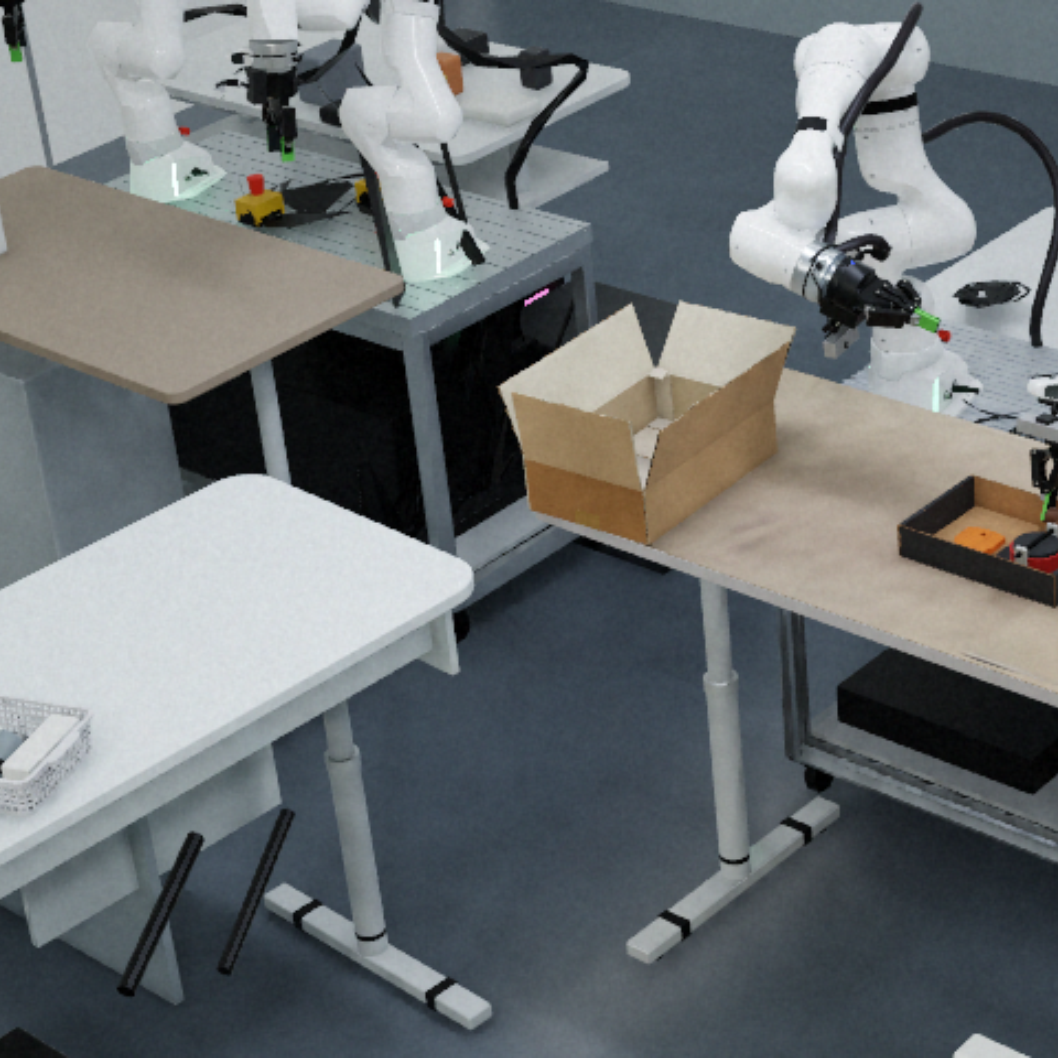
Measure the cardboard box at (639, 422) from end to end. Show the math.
Physical size ≈ 52.0 cm
Edge pixels: (526, 494), (795, 326)
Size in pixels = sqrt((795 - 526)^2 + (494 - 326)^2) = 317 px
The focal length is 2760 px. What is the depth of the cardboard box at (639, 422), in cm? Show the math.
Depth = focal length * physical size / size in pixels = 2760 * 52.0 / 317 = 452.7 cm
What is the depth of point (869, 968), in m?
4.75
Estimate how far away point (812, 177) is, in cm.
417.2
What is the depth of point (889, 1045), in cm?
456.6
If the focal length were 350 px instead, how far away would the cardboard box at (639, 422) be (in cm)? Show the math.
Depth = focal length * physical size / size in pixels = 350 * 52.0 / 317 = 57.4 cm
